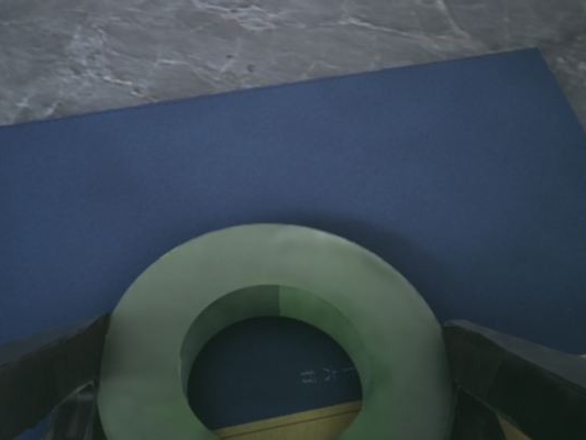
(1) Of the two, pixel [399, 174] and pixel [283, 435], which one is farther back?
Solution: Pixel [399, 174].
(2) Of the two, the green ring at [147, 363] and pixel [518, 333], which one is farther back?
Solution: Pixel [518, 333].
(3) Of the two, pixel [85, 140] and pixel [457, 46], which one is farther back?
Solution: Pixel [457, 46].
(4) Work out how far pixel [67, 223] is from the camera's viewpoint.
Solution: About 15.6 cm.
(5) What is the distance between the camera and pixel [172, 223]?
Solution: About 15.7 cm.
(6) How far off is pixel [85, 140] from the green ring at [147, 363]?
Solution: About 6.9 cm.
